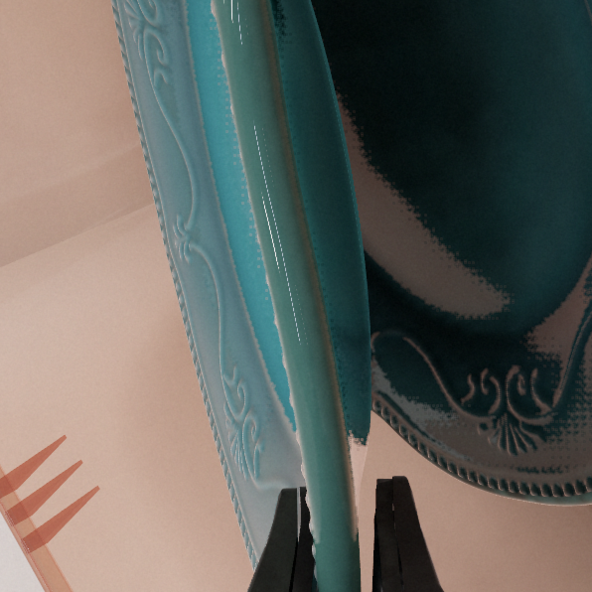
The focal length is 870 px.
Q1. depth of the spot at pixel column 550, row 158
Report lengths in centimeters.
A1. 18.1 centimetres.

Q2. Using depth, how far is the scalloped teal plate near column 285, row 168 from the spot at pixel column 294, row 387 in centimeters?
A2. 2.3 centimetres.

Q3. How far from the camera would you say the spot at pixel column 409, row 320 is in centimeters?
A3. 25.4 centimetres.

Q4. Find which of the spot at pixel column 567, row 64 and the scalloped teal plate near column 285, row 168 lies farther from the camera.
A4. The spot at pixel column 567, row 64.

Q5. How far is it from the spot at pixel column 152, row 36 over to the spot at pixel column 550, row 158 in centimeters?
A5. 12.4 centimetres.

